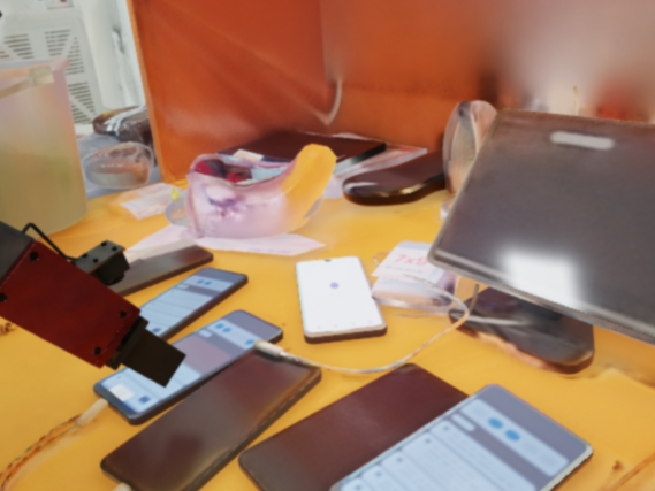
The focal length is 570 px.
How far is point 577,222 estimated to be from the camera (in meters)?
0.472

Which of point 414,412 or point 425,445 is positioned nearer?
point 425,445

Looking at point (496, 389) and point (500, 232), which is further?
point (500, 232)

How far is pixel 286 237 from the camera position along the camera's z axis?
2.497ft

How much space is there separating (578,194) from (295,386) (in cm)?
28.0

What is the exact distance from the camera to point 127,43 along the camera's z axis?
5.931 feet

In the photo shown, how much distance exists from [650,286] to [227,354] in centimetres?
34.0

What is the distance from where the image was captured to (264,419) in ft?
1.376

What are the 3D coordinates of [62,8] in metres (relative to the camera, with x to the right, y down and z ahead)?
(-0.653, -0.584, 1.416)

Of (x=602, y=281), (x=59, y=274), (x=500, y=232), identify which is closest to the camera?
(x=59, y=274)

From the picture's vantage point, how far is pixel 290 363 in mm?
482

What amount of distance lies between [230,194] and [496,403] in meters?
0.437

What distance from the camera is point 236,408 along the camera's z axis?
1.419 feet

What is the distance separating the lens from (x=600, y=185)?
47.1 cm

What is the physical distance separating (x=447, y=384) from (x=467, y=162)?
0.477 metres

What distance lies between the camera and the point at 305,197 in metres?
0.733

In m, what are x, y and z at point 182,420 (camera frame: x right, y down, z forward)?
(-0.108, 0.131, 0.424)
